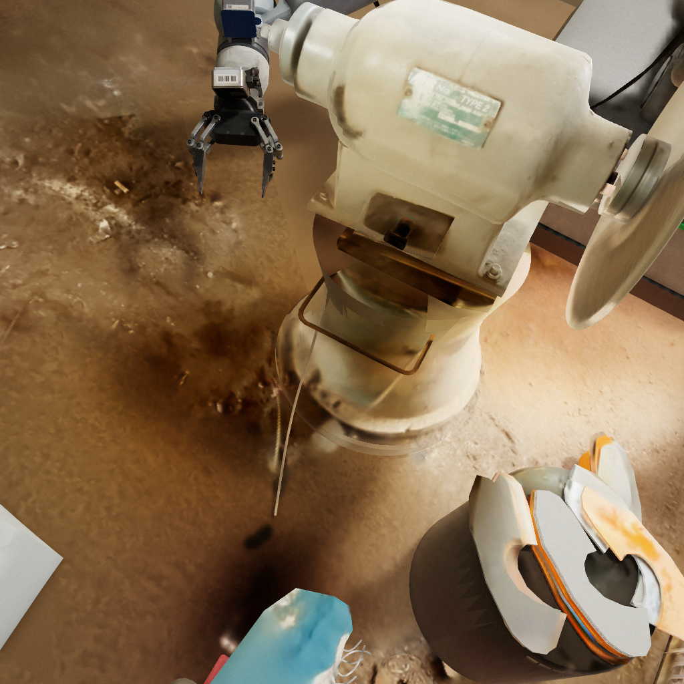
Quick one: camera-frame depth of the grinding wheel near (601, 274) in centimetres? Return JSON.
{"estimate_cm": 50.3}
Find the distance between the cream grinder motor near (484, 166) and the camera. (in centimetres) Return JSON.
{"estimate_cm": 47.6}
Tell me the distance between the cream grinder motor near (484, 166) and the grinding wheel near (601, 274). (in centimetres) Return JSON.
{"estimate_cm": 14.0}
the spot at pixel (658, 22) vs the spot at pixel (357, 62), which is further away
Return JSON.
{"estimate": "spot at pixel (658, 22)"}
